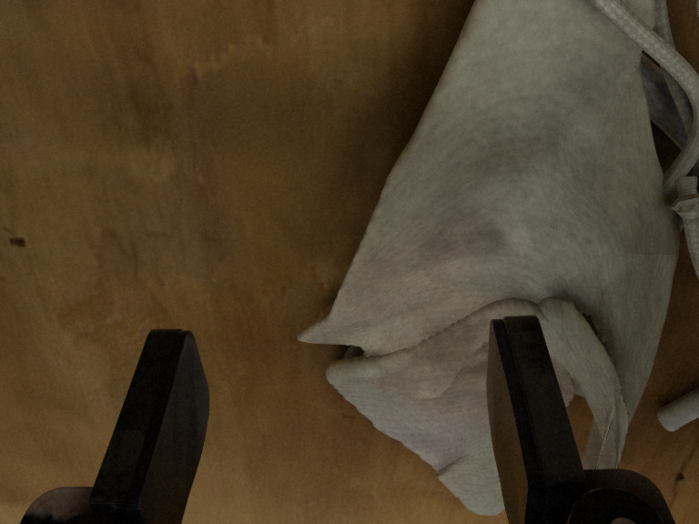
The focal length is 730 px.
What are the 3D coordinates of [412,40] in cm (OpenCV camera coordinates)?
(2.1, -7.4, 24.3)

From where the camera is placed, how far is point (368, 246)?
0.249m

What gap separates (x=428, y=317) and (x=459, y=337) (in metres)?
0.016

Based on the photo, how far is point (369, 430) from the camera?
0.363 m

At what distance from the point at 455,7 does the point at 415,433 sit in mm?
201

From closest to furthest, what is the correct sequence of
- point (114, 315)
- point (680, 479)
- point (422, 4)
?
point (422, 4) < point (114, 315) < point (680, 479)

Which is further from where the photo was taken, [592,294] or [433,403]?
[433,403]

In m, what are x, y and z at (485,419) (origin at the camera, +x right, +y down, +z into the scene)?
(0.061, 0.071, 0.331)

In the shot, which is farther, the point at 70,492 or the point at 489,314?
the point at 489,314

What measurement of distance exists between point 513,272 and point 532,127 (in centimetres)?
5.4

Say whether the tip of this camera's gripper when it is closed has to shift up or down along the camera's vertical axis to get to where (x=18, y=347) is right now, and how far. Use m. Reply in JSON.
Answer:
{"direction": "down", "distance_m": 0.025}

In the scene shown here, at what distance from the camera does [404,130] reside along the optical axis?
263mm

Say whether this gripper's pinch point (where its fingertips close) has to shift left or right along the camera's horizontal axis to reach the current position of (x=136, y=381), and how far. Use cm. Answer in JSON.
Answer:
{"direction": "left", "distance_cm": 3.3}

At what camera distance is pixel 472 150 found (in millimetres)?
227

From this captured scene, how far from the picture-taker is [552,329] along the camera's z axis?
0.261 metres

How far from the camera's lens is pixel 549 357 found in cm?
11.6

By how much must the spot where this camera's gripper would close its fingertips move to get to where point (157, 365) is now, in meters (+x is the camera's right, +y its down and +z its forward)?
(-0.030, 0.003, -0.015)

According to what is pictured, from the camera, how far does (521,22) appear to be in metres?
0.210

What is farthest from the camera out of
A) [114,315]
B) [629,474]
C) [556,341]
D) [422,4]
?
[114,315]

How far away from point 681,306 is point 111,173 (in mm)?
239

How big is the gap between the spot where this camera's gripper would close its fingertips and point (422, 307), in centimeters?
13.5

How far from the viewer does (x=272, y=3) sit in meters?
0.237

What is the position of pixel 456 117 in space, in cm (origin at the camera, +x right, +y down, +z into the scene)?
(3.3, -4.4, 22.4)

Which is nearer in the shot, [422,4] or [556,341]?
[422,4]

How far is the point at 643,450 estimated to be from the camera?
36.8 cm

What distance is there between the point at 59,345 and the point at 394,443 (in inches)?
6.57

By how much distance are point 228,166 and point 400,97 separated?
0.069 metres
